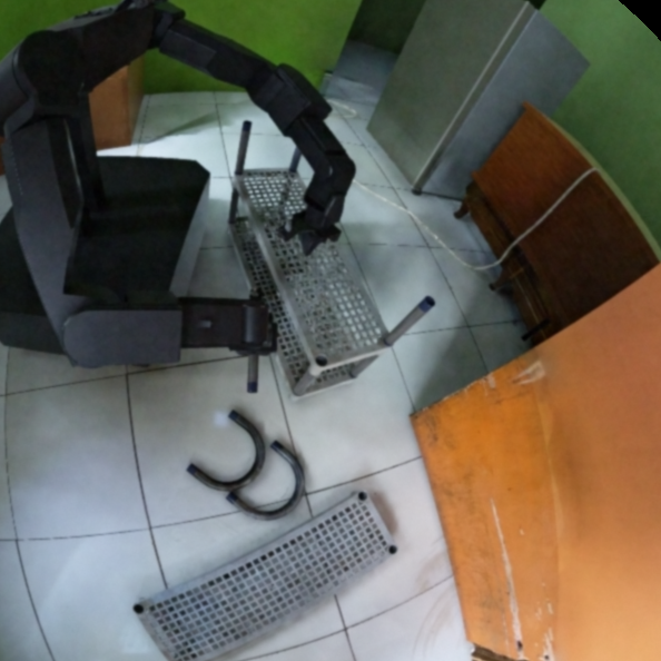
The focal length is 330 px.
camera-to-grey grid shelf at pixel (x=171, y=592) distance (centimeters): 49.9
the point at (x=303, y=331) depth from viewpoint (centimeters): 68.9
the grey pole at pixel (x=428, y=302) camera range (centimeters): 61.9
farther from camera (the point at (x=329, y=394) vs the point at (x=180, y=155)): point at (x=180, y=155)
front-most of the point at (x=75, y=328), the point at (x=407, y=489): point at (x=75, y=328)
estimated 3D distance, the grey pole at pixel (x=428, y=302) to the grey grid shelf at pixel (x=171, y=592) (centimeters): 83.5
